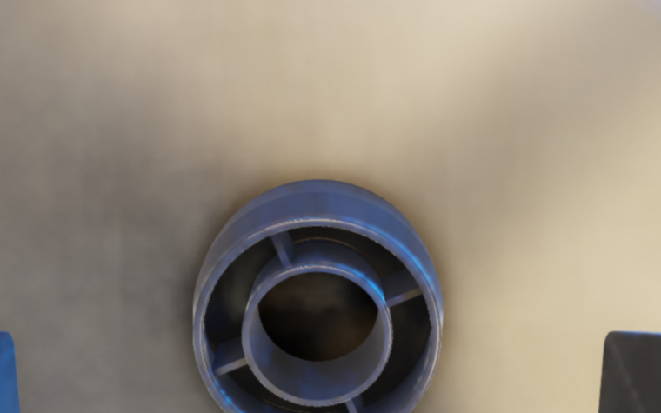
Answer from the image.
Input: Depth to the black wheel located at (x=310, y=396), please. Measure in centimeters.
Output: 11.3 cm
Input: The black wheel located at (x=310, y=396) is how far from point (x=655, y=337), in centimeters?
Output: 5.9 cm
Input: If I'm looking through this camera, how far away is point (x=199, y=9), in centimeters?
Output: 12.1 cm
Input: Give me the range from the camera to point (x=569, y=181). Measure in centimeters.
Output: 12.8 cm
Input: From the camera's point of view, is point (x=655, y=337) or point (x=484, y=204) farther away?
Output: Point (x=484, y=204)
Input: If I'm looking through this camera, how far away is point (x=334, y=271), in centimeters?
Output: 10.7 cm
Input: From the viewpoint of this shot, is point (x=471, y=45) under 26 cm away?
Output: Yes
